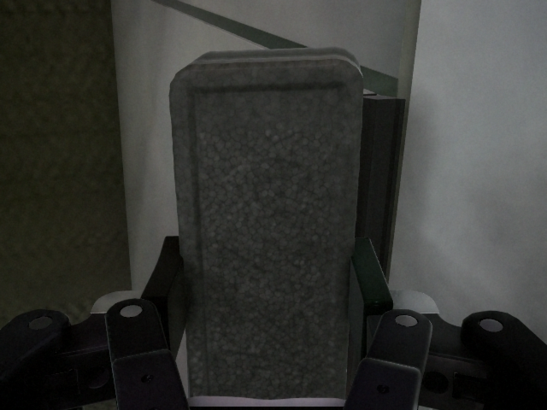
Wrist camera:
Query: Estimate how far from the lens the gray eraser block seen at (285, 197) is. I need it in cm.
Result: 16.0 centimeters
Query: Which object, the spot at (344, 31) or the spot at (485, 253), has more distance to the camera?
Result: The spot at (344, 31)
Query: please estimate depth for the spot at (132, 83)
I need it in cm.
Result: 87.2 centimeters
Query: Relative to the camera, is the spot at (426, 299) farther off than the spot at (497, 324)? (Y/N)
Result: Y
Query: Compute the depth of the spot at (157, 227) in camera coordinates. I need it in cm.
Result: 80.7 centimeters
